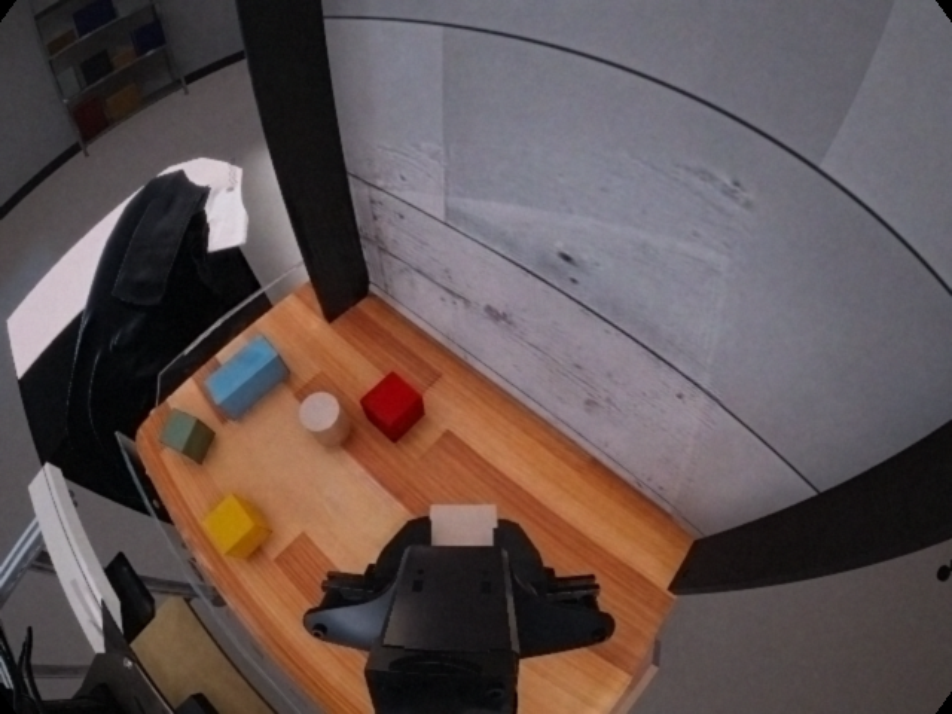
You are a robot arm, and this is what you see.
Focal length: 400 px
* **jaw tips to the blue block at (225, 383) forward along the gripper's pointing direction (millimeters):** 89
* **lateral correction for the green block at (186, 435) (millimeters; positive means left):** 197
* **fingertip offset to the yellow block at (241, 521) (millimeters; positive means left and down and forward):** (137, 22, 32)
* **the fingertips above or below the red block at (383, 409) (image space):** below
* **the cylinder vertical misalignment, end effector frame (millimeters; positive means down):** -27
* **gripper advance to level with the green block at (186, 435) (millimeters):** 61
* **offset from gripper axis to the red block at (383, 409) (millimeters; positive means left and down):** (53, -40)
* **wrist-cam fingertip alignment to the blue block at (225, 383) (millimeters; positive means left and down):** (176, -55)
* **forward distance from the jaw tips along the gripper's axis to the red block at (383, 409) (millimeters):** 84
